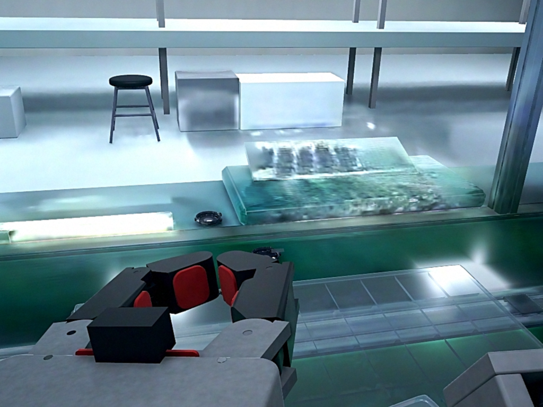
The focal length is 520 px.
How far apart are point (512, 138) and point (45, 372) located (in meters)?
0.878

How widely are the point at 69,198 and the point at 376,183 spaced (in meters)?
0.606

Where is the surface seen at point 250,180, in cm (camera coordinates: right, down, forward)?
(-4.2, -4.6, 102.7)

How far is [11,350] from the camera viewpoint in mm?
604

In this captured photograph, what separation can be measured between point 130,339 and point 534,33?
0.853 metres

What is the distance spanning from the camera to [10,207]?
973 millimetres

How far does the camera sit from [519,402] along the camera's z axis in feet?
0.467

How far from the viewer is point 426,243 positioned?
88.6 centimetres

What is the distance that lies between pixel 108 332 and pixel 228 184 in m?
0.750

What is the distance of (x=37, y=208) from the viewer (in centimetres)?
97.4

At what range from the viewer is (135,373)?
278 millimetres

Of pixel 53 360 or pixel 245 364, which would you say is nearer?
pixel 245 364

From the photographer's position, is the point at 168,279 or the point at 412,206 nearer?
the point at 168,279

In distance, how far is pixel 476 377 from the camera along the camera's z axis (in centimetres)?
15.5

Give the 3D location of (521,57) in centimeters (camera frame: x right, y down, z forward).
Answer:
(43.3, -25.3, 89.6)

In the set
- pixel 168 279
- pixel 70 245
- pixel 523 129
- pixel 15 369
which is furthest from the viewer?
pixel 523 129

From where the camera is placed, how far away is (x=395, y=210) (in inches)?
38.30
